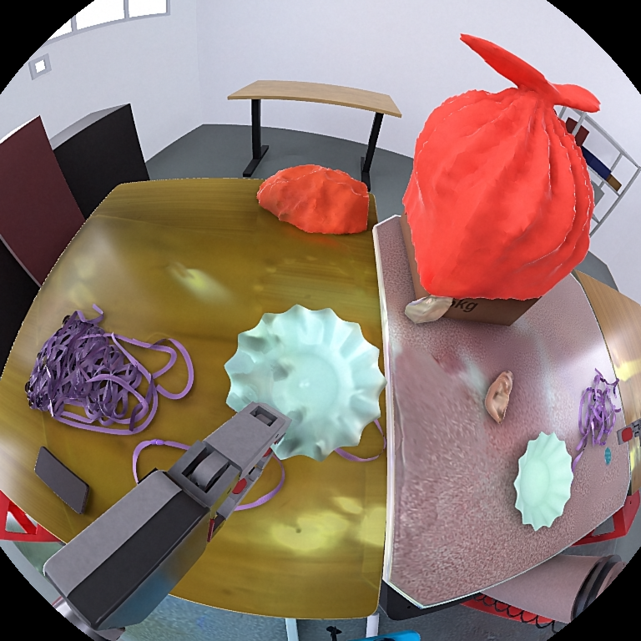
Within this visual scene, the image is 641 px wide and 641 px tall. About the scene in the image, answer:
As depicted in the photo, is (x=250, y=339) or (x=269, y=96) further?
(x=269, y=96)

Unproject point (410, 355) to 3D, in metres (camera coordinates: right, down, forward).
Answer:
(0.156, 0.060, 0.450)

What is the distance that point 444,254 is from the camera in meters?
0.37

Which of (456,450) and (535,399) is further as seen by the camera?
(535,399)

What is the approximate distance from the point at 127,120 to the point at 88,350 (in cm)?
141.7

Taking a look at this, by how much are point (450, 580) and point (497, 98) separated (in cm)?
73.4

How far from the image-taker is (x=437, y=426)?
0.39 meters

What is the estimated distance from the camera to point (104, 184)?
100.3 cm

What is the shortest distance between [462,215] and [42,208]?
4.711 feet

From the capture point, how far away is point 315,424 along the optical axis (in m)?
0.31

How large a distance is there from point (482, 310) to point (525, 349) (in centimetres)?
16.6

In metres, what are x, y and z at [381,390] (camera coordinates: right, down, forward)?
(0.072, 0.083, 0.310)

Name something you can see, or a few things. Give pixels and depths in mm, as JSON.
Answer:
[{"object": "phone", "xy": [67, 485], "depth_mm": 255}, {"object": "pale green fluted dish", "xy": [309, 384], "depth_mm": 335}, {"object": "red bag", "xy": [320, 189], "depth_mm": 590}]

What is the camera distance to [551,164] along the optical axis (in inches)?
8.56

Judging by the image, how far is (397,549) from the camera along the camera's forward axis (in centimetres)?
28.2

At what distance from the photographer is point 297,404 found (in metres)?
0.32

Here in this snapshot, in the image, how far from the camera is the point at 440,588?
9.48 inches

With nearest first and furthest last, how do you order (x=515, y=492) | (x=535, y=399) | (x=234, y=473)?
(x=234, y=473) → (x=515, y=492) → (x=535, y=399)
